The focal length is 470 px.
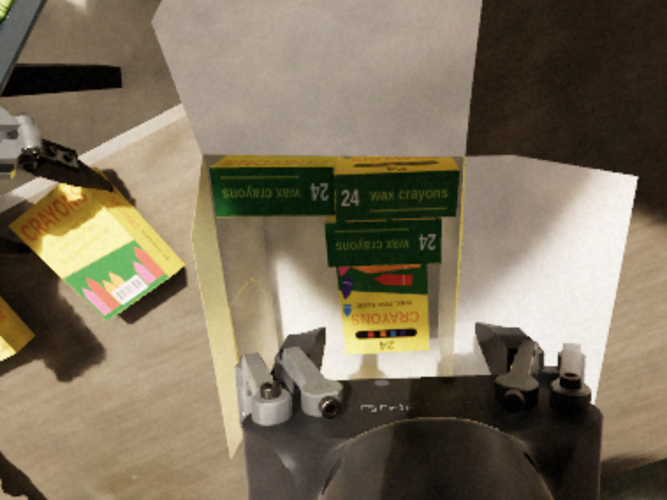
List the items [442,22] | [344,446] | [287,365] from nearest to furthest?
[344,446] < [287,365] < [442,22]

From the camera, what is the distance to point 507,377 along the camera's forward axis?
0.121 meters

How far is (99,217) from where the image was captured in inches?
14.07

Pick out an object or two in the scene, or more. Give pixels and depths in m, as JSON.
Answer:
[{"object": "crayon box", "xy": [94, 250], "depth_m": 0.367}]

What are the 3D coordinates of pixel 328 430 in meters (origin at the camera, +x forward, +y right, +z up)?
(0.113, -0.001, -0.044)

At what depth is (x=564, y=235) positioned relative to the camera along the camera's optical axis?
0.221 meters

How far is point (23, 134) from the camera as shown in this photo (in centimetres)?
28.5

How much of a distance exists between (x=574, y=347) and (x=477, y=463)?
3.29 inches

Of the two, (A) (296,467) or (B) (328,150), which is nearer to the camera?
(A) (296,467)

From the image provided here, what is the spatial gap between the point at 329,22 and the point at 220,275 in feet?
0.501

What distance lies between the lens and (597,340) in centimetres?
22.4

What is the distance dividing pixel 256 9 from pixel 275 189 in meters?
0.093

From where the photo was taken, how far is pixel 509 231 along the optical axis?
24.3 cm

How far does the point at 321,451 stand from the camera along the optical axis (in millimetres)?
105

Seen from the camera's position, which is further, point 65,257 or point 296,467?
point 65,257

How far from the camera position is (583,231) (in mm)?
213

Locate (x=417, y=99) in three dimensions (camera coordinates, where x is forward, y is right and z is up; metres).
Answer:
(0.225, 0.042, 0.072)

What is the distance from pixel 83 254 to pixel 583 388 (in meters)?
0.358
